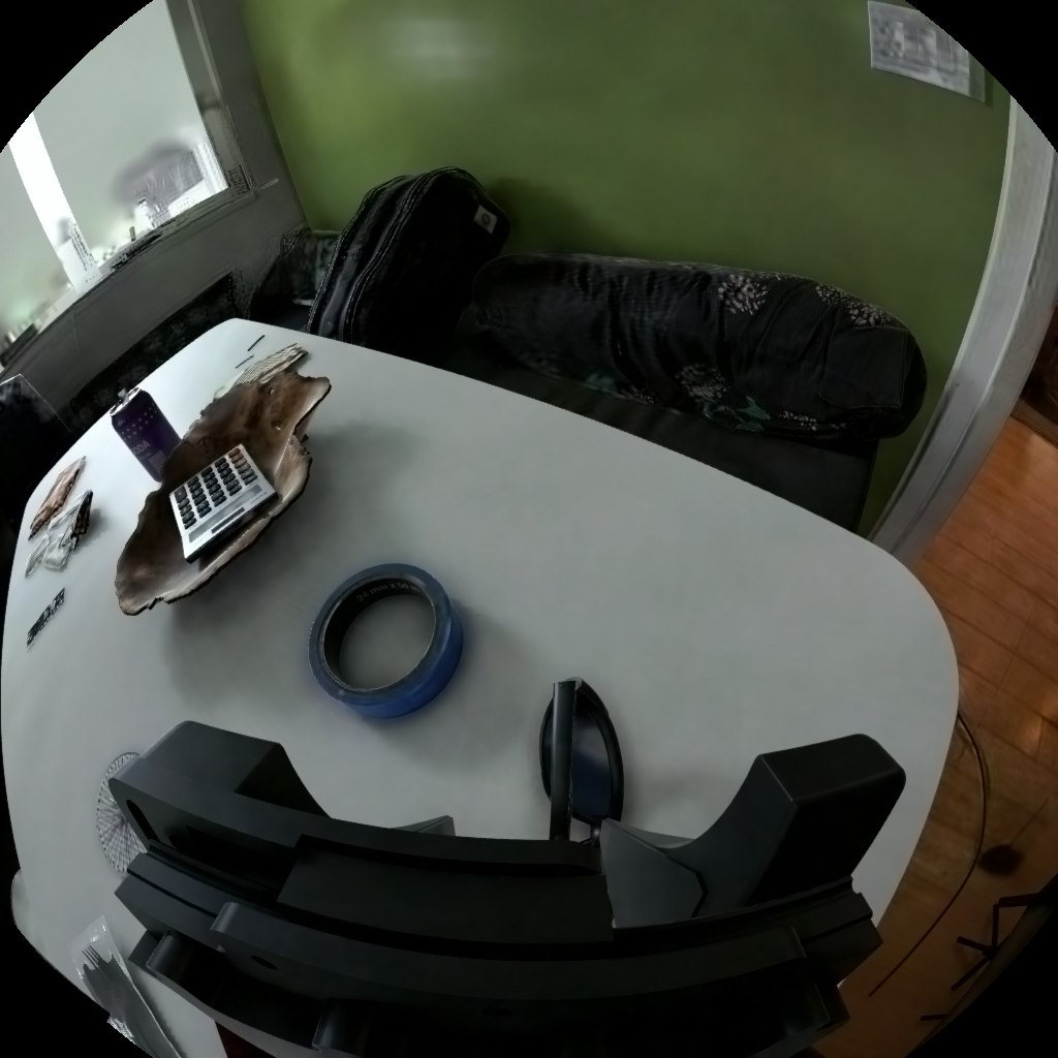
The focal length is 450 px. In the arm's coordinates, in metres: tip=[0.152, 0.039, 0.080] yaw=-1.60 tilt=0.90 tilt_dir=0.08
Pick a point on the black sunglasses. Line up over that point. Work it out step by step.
Black sunglasses: pixel (595, 798)
Where the gripper would land: (549, 830)
Error right in the image ~ 0.024 m
Error up in the image ~ 0.016 m
Image right, in the arm's axes = (cos(yaw), sin(yaw)) = (cos(-1.60), sin(-1.60)) = (-0.029, -1.000)
Image up, in the arm's axes = (-sin(yaw), cos(yaw)) = (1.000, -0.029)
Move = error right * image right + error up * image up = 0.024 * (-0.029, -1.000) + 0.016 * (1.000, -0.029) = (0.015, -0.024) m
Goal = tip + move = (0.152, 0.039) + (0.015, -0.024) = (0.167, 0.015) m
Distance to move = sqrt(0.015**2 + (-0.024)**2) = 0.028 m
Already lined up (within 0.02 m)? 0.028 >= 0.02, so no
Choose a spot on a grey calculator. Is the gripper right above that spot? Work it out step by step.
Grey calculator: pixel (217, 496)
Where the gripper would land: (549, 830)
Error right in the image ~ -0.302 m
Error up in the image ~ 0.234 m
Image right, in the arm's axes = (cos(yaw), sin(yaw)) = (cos(-1.60), sin(-1.60)) = (-0.029, -1.000)
Image up, in the arm's axes = (-sin(yaw), cos(yaw)) = (1.000, -0.029)
Move = error right * image right + error up * image up = -0.302 * (-0.029, -1.000) + 0.234 * (1.000, -0.029) = (0.243, 0.295) m
Goal = tip + move = (0.152, 0.039) + (0.243, 0.295) = (0.395, 0.334) m
Distance to move = sqrt(0.243**2 + 0.295**2) = 0.382 m
Lined up (within 0.02 m)? 0.382 >= 0.02, so no
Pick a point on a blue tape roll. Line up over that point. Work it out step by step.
Blue tape roll: pixel (408, 577)
Where the gripper would land: (549, 830)
Error right in the image ~ -0.083 m
Error up in the image ~ 0.142 m
Image right, in the arm's axes = (cos(yaw), sin(yaw)) = (cos(-1.60), sin(-1.60)) = (-0.029, -1.000)
Image up, in the arm's axes = (-sin(yaw), cos(yaw)) = (1.000, -0.029)
Move = error right * image right + error up * image up = -0.083 * (-0.029, -1.000) + 0.142 * (1.000, -0.029) = (0.144, 0.079) m
Goal = tip + move = (0.152, 0.039) + (0.144, 0.079) = (0.296, 0.118) m
Distance to move = sqrt(0.144**2 + 0.079**2) = 0.164 m
Already lined up (within 0.02 m)? 0.164 >= 0.02, so no
